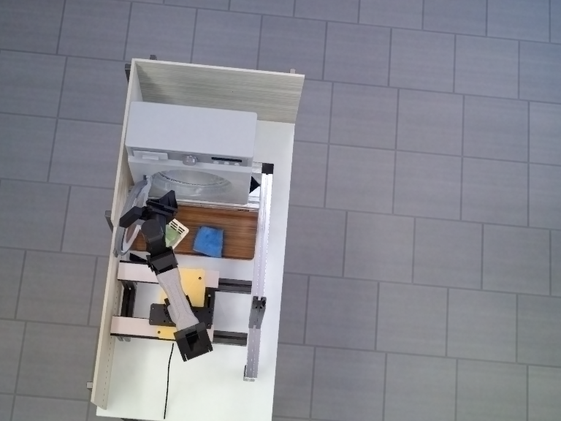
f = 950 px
From the camera, how far is the surface at column 532, row 247? Measure in m.
Somewhere near 4.20m.

checking depth order, the blue cloth near column 204, row 243 or the surface at column 487, row 389 nearer the camera?
The nearer one is the blue cloth near column 204, row 243.

Does the washing machine soap drawer near column 151, row 154 appear closer to the camera than the surface at column 477, row 282 in this picture?
yes

How far away from the viewer does the surface at column 397, row 359 sit? Measure in m.
Maybe 4.03m.

farther from camera: the surface at column 183, row 137 or the surface at column 31, row 129?
The surface at column 31, row 129 sits farther back.

Find the depth of the surface at column 71, row 229. Measure in m.
That's 4.10m.

